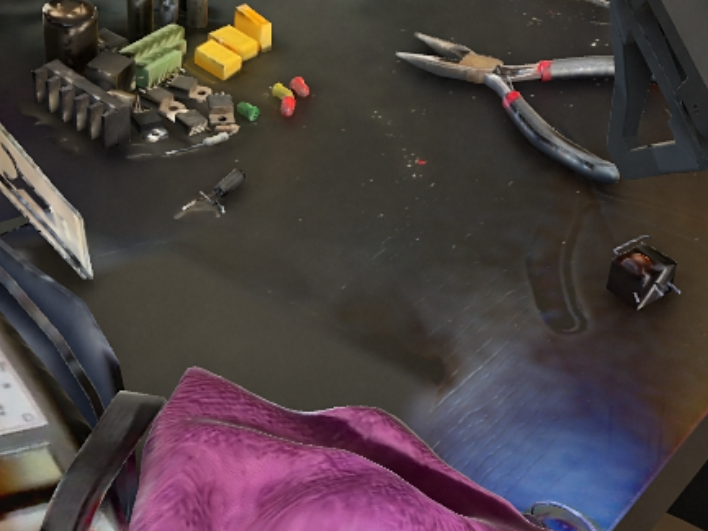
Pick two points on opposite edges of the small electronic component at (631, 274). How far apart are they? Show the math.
Physical size ~ 2.6 cm
Edges: (606, 285), (673, 259)
Size in the image = sqrt((673 - 606)**2 + (285 - 259)**2) = 72 px
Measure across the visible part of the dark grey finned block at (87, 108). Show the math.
Physical size ~ 4.8 cm
Edges: (32, 72), (130, 136)
Size in the image = sqrt((130 - 32)**2 + (136 - 72)**2) = 117 px
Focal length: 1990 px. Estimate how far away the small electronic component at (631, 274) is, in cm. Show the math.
Depth = focal length * physical size / size in the image = 1990 * 2.6 / 72 = 71.9 cm
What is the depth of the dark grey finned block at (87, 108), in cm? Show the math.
Depth = focal length * physical size / size in the image = 1990 * 4.8 / 117 = 81.6 cm
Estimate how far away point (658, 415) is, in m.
0.68
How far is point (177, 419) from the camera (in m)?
0.56
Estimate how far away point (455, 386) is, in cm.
68.0
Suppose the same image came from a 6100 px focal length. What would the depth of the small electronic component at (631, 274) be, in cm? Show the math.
Depth = focal length * physical size / size in the image = 6100 * 2.6 / 72 = 220.3 cm
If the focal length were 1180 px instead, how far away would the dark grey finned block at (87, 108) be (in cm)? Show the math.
Depth = focal length * physical size / size in the image = 1180 * 4.8 / 117 = 48.4 cm
